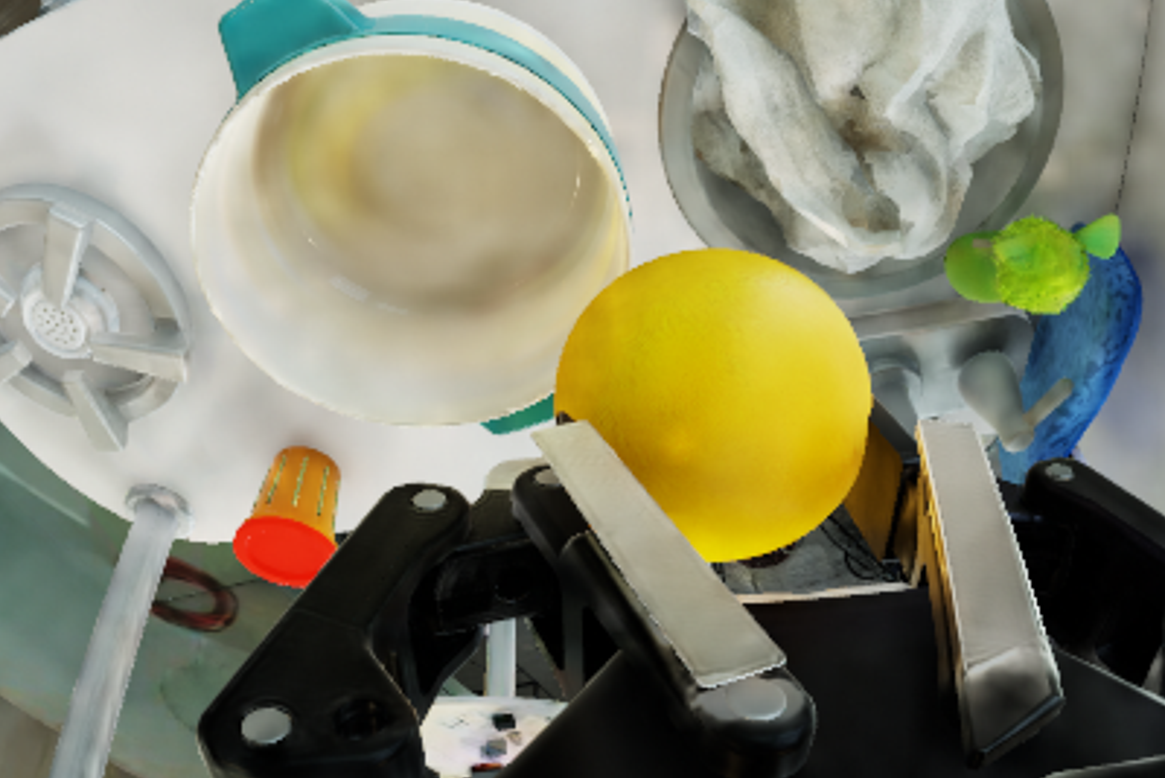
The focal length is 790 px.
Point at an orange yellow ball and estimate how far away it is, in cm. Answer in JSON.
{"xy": [703, 354], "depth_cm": 12.9}
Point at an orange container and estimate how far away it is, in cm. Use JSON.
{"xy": [304, 499], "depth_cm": 34.3}
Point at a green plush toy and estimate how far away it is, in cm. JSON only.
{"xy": [1009, 254], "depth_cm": 25.6}
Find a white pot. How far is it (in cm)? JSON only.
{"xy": [359, 287], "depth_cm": 27.3}
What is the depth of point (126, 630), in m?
0.331
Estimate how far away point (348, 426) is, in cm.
36.2
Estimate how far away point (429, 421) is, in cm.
24.2
